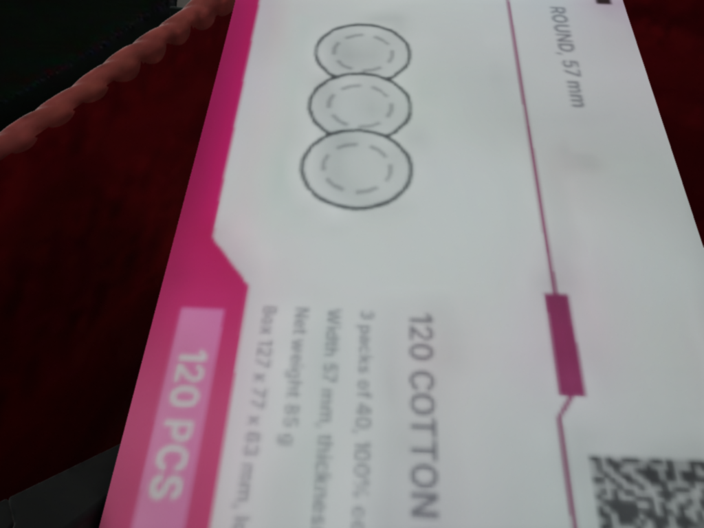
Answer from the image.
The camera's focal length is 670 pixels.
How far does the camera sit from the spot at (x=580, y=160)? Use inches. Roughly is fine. 4 inches.
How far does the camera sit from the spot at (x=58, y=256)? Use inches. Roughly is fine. 6 inches.
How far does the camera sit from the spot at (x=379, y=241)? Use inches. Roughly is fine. 4 inches.
